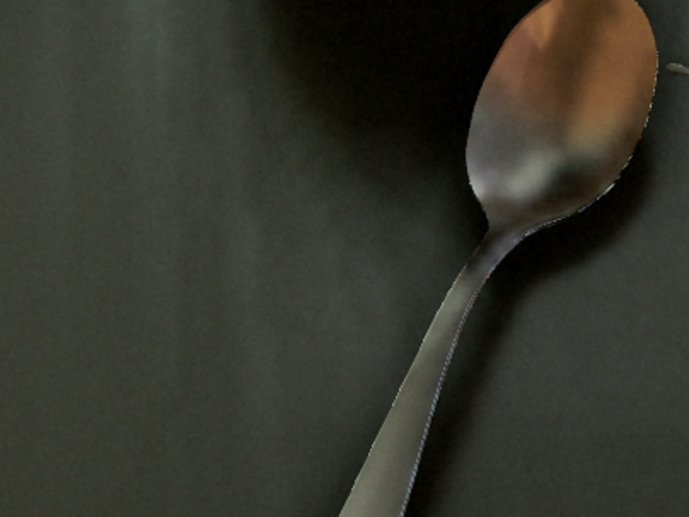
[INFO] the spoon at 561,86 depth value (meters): 0.515
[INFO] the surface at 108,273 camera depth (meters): 0.497
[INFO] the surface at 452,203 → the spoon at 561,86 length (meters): 0.034
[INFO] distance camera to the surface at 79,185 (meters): 0.514
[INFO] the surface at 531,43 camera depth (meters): 0.516
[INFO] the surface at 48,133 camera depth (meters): 0.524
